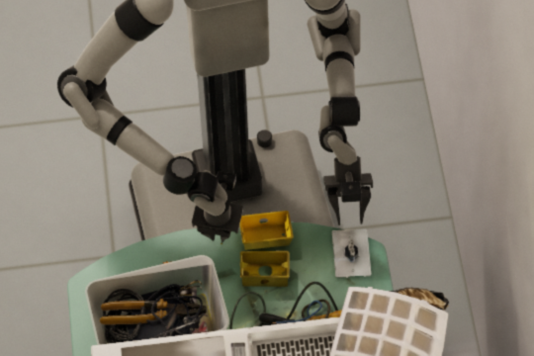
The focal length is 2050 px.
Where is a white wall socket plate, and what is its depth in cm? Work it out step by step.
Location: (350, 250)
Endpoints: (334, 254), (368, 251)
Span in pixels = √((368 - 334)² + (254 - 251)²) = 34 px
Real span ≈ 7.6 cm
Distance from the camera = focal length × real span / span in pixels = 2050 × 7.6 / 34 = 458.2 cm
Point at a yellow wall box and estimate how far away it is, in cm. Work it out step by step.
Location: (270, 237)
Endpoints: (241, 233), (291, 227)
Span in pixels = √((291 - 241)² + (233 - 227)²) = 50 px
Real span ≈ 11.7 cm
Distance from the camera = focal length × real span / span in pixels = 2050 × 11.7 / 50 = 479.7 cm
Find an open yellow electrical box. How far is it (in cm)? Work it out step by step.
Location: (275, 280)
Endpoints: (240, 268), (289, 268)
Span in pixels = 289 - 240 = 49 px
Real span ≈ 10.9 cm
Distance from the camera = focal length × real span / span in pixels = 2050 × 10.9 / 49 = 456.0 cm
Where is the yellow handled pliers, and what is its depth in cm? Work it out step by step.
Location: (121, 320)
Endpoints: (100, 321), (156, 318)
Span in pixels = √((156 - 100)² + (321 - 318)²) = 56 px
Real span ≈ 11.7 cm
Distance from the camera = focal length × real span / span in pixels = 2050 × 11.7 / 56 = 428.3 cm
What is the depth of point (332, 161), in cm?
553.7
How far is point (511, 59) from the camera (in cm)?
428.1
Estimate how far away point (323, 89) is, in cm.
567.0
